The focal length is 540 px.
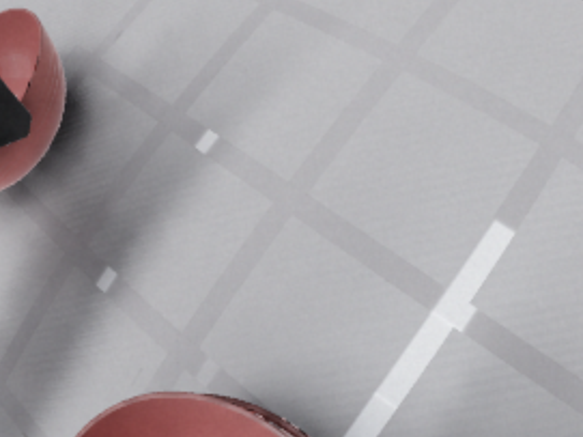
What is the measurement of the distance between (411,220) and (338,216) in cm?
3.3

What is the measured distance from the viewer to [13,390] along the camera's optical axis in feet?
0.89

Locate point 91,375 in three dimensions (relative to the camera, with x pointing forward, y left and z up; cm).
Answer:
(25.7, 10.4, -7.6)

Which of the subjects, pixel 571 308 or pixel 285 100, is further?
pixel 285 100

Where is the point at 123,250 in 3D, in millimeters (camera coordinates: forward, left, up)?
(275, 87, -15)

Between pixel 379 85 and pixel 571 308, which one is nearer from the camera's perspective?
pixel 571 308

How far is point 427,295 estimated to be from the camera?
220 mm

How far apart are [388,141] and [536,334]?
0.364ft

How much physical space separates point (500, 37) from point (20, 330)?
0.30 meters

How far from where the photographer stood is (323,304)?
0.763ft

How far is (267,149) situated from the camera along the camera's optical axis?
268mm

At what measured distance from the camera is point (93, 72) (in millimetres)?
330

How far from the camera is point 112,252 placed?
0.28 meters

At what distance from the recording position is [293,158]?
0.26 metres

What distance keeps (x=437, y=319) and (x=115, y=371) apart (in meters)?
0.16

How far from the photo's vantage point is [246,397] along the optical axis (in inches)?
9.02

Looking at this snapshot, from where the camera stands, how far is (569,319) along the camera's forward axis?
0.651 ft

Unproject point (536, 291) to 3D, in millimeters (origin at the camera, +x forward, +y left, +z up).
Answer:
(207, -101, -29)

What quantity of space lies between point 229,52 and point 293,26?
39 millimetres

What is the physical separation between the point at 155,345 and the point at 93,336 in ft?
0.13
